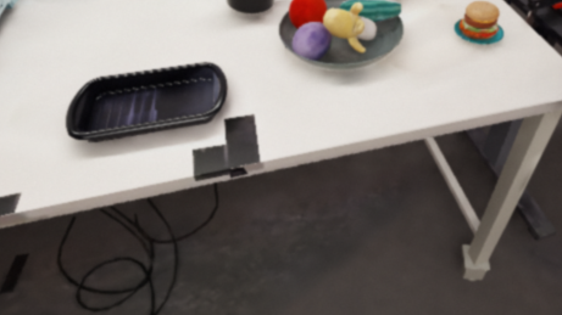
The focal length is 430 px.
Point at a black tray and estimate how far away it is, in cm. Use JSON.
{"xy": [142, 97], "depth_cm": 76.0}
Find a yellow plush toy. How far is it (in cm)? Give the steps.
Pixel: (354, 32)
Edge pixels: (342, 37), (362, 6)
Apparent size = √((362 − 342)² + (37 − 6)²) = 37 px
Physical size ≈ 7.1 cm
Depth = focal length × physical size ÷ apparent size = 430 × 7.1 ÷ 37 = 82.5 cm
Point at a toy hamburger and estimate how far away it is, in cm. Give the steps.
Pixel: (478, 9)
Edge pixels: (465, 11), (499, 11)
Apparent size = 499 − 465 = 34 px
Physical size ≈ 6.5 cm
Depth = focal length × physical size ÷ apparent size = 430 × 6.5 ÷ 34 = 82.2 cm
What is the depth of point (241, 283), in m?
1.283
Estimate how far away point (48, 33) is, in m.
0.908
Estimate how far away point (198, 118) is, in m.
0.683
